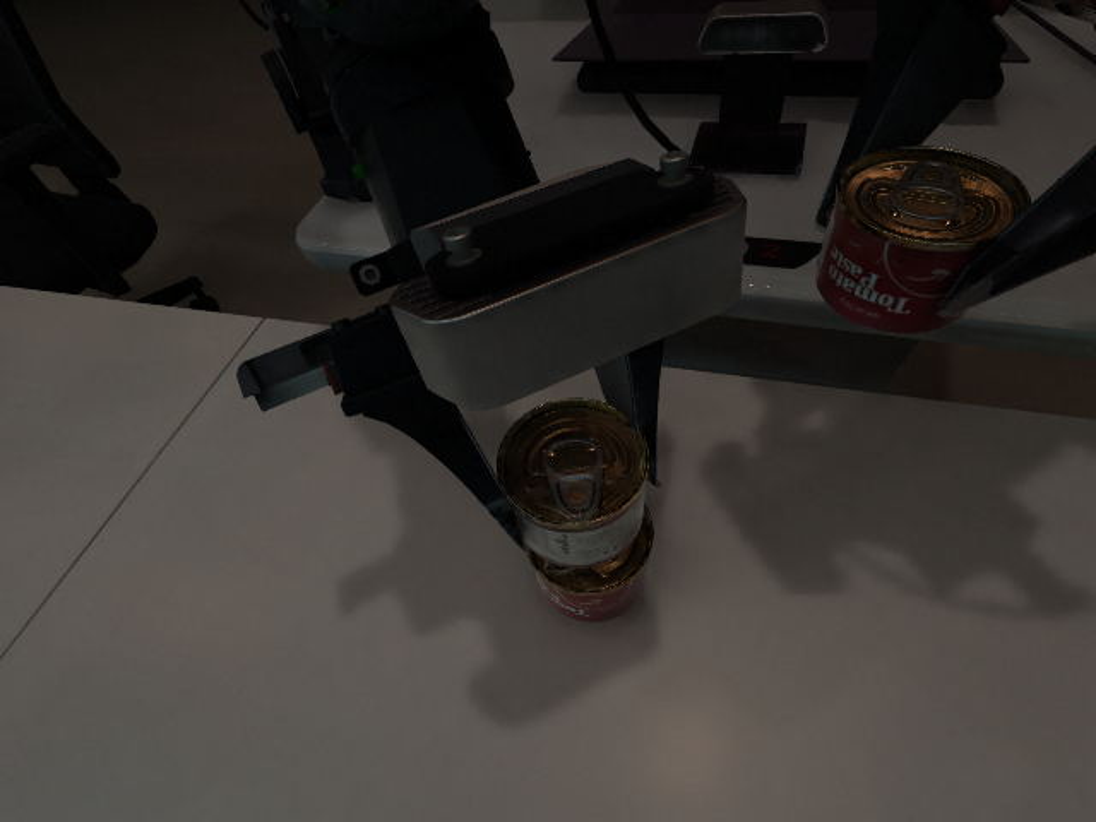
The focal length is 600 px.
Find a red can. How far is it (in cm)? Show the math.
Location: (894, 230)
Edge pixels: (856, 323), (958, 150)
Size in pixels = √((958 - 856)² + (323 - 150)²) = 201 px
True size ≈ 6.6 cm
Depth = focal length × true size / size in pixels = 600 × 6.6 / 201 = 19.7 cm
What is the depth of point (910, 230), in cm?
18.4
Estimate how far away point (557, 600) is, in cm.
25.6
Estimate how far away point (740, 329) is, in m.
0.605
